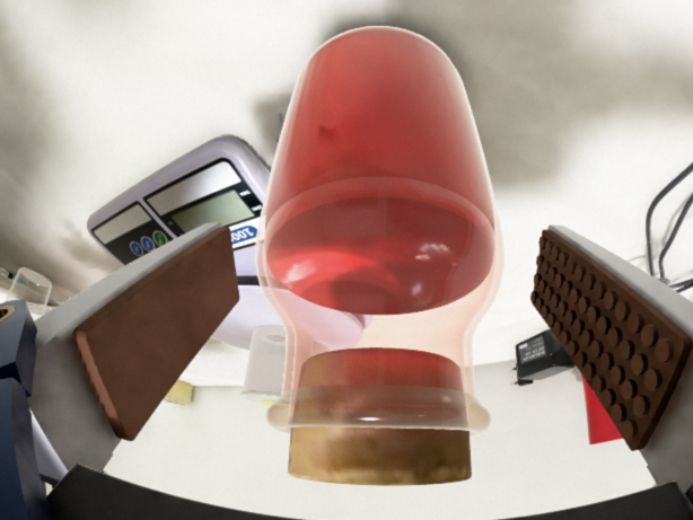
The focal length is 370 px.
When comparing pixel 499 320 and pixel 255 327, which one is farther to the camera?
pixel 499 320

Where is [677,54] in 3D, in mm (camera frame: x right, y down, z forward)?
(142, -92, 97)

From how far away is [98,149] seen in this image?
175mm

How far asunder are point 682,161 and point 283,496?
68.2cm

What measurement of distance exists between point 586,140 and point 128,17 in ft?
0.707

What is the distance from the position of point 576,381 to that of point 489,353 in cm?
13.1

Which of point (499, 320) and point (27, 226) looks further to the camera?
point (499, 320)

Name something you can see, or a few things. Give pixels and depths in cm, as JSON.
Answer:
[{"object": "dark grey cable", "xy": [670, 239], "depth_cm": 19.1}]

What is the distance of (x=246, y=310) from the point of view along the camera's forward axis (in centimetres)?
25.5

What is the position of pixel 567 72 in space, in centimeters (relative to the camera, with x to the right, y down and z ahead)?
(9.1, -7.9, 12.2)

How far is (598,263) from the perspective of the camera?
2.27 inches

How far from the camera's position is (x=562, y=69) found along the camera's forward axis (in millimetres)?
121

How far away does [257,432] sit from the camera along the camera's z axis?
0.636 meters

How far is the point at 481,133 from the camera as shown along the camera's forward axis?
0.159m

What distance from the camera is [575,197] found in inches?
7.39

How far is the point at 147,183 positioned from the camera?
187 mm

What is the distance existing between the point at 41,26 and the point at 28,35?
0.036ft

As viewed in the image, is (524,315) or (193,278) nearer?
(193,278)
